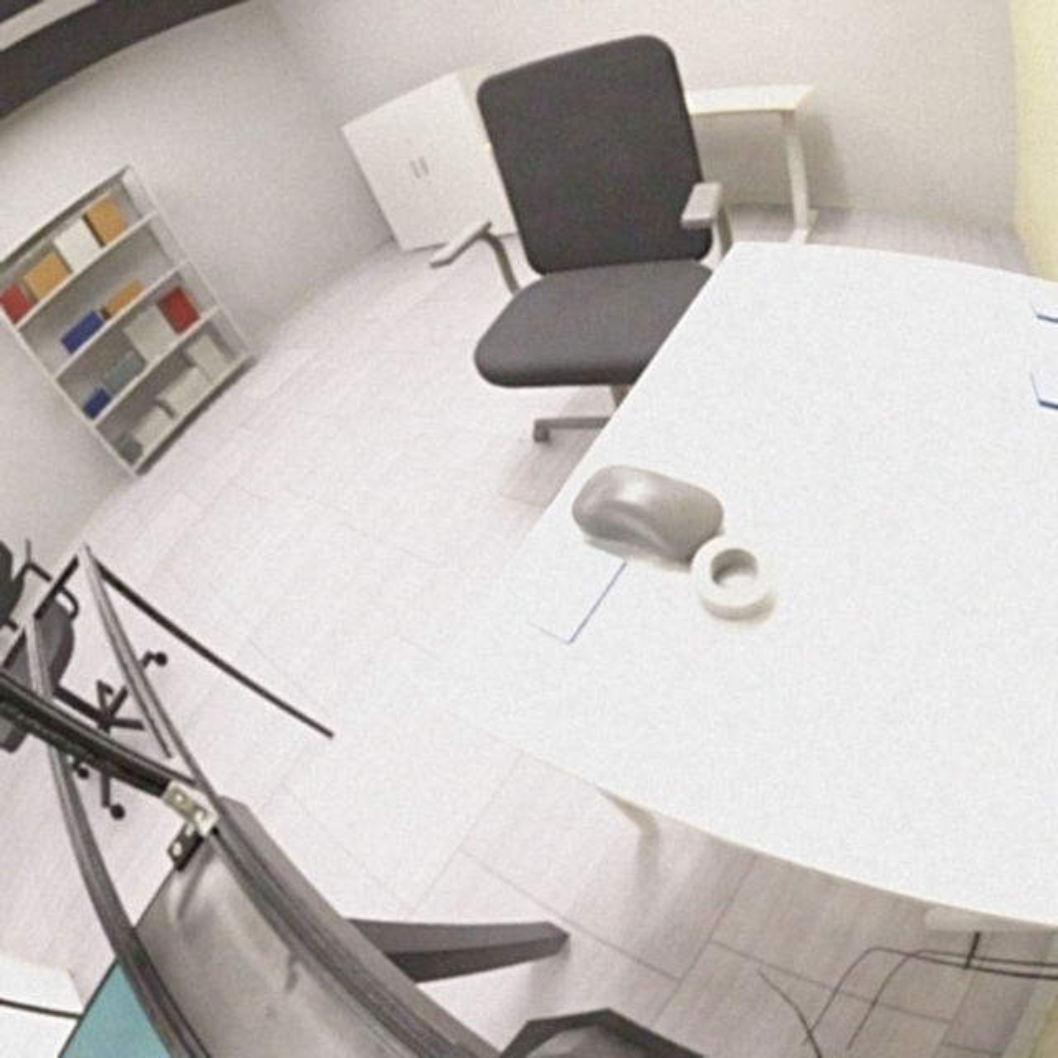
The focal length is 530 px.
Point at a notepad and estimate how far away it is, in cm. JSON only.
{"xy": [574, 600], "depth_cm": 34.1}
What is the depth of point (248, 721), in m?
1.288
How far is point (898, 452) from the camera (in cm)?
32.7
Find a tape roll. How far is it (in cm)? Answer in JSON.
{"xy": [706, 595], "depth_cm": 29.5}
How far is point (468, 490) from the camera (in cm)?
159.6
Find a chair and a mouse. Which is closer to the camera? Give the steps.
Chair: at (612, 184), depth: about 108.2 cm
Mouse: at (645, 519), depth: about 33.4 cm
Depths: 33.4 < 108.2
Closer to the camera: mouse
